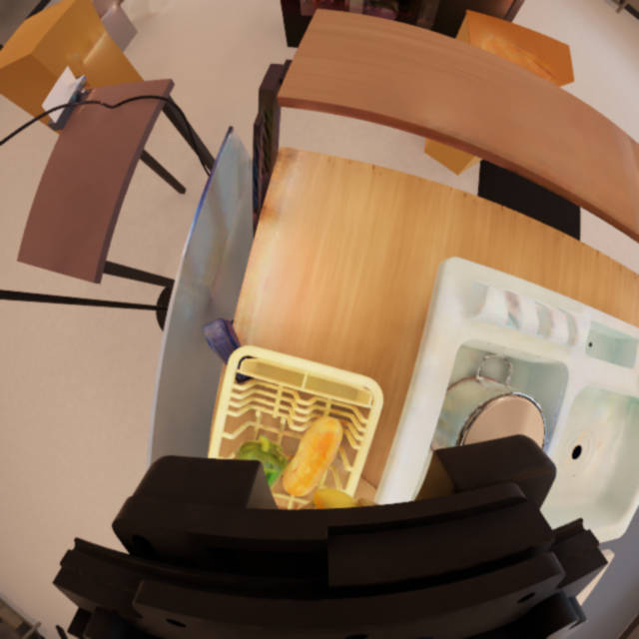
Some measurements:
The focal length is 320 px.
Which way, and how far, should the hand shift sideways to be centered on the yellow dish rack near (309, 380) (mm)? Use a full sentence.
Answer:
The arm's lateral step to align the jaws with the yellow dish rack near (309, 380) is 17 millimetres left.
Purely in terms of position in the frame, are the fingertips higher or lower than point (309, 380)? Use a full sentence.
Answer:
In the frame, the fingertips appear lower than point (309, 380).
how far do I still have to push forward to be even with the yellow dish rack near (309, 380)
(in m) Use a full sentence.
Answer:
The forward offset of the yellow dish rack near (309, 380) from the gripper's fingertips along the tool axis is 0.154 metres.
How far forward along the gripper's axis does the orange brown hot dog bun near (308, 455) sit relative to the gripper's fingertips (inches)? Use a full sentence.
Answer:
The orange brown hot dog bun near (308, 455) lies ahead of the gripper tips, along the gripper axis, by 4.6 inches.
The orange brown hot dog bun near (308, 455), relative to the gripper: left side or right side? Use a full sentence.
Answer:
To line up with the orange brown hot dog bun near (308, 455), the gripper must shift left.
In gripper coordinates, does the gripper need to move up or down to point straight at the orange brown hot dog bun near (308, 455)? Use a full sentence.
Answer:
In the gripper's own frame, the vertical direction toward the orange brown hot dog bun near (308, 455) is down.
